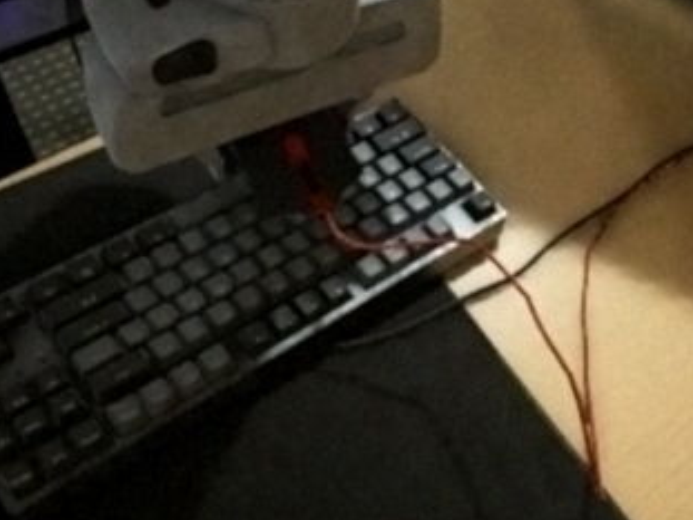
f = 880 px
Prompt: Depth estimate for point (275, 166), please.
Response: Depth: 540 mm.

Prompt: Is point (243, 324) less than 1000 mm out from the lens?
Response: Yes

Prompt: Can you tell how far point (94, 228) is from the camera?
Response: I'd say 629 mm.

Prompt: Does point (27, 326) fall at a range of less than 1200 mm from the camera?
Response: Yes

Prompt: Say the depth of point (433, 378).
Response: It's 583 mm away.

